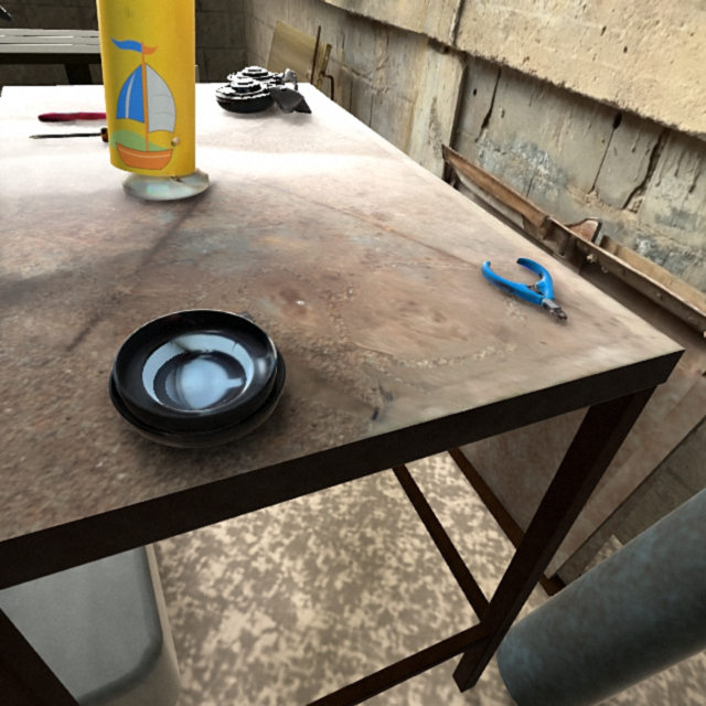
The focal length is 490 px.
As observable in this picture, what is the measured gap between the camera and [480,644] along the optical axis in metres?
0.804

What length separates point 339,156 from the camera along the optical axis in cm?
73.4

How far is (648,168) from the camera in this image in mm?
937

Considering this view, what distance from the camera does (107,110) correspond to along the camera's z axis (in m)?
0.519

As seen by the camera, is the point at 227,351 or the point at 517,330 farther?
the point at 517,330

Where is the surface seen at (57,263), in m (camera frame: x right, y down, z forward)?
(-0.260, -0.079, 0.432)

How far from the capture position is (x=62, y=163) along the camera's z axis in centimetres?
63.4

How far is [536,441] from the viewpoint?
44.11 inches

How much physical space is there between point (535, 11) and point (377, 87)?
90.3 cm

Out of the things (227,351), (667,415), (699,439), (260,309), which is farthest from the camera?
(699,439)

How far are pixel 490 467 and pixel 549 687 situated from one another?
0.513 meters

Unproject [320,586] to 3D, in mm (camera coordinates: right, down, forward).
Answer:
(-70, 501, 1054)

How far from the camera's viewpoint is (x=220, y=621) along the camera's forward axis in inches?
38.79

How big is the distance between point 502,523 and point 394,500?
267 millimetres

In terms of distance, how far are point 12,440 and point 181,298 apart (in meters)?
0.164

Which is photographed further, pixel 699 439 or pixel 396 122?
pixel 396 122

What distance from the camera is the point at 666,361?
425 mm
